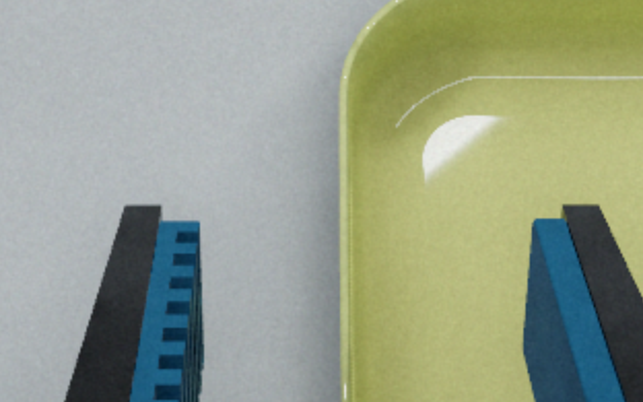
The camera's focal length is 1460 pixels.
Is it the case that the spot at (112, 330) lies farther from the camera than the spot at (388, 50)? Reply YES or NO.
NO
What's the range from the camera to the spot at (538, 165)? (in cm)
about 20.0 cm
Depth to the spot at (36, 275), please. (in cm)
about 19.8 cm
What depth does the camera see the spot at (161, 192) at? (in cm)
about 20.3 cm
How far away from the viewer does the spot at (81, 370) sit? (in cm)
about 11.9 cm
